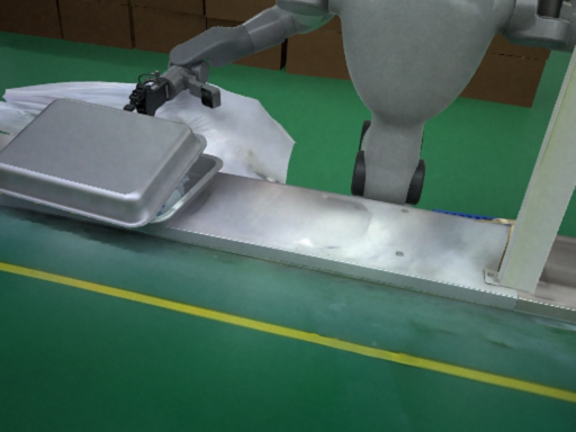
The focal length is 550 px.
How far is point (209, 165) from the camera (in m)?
1.165
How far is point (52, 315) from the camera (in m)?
0.850
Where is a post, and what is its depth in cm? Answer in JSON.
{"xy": [534, 222], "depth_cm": 86.6}
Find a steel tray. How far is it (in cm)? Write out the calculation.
Location: (123, 162)
Edge pixels: (11, 139), (180, 182)
Span in the image = √((180 − 11)² + (182 − 139)²) = 174 px
Real span ≈ 33.5 cm
Distance = focal length × real span ÷ span in the image = 550 × 33.5 ÷ 174 = 105.9 cm
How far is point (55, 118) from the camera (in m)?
1.078
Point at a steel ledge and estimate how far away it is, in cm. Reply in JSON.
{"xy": [321, 218], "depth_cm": 107.9}
